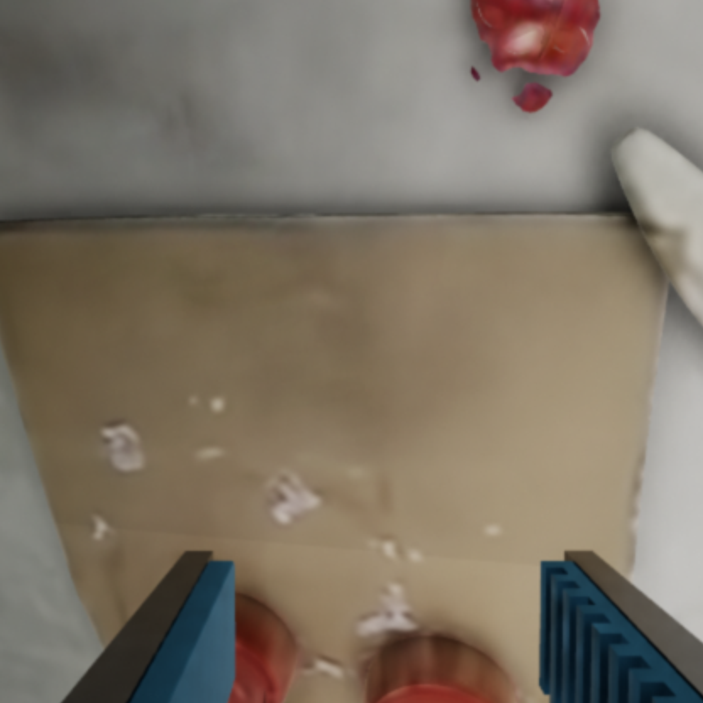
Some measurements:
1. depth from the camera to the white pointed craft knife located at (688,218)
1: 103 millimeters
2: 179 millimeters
1
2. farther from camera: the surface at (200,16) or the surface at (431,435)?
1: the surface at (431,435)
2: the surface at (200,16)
1
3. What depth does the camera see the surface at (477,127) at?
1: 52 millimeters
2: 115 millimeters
2
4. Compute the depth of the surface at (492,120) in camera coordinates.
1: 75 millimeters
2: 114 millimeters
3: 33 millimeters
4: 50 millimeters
2
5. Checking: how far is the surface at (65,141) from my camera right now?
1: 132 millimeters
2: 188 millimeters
1
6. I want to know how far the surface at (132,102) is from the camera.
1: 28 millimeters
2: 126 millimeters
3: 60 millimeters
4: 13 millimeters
2
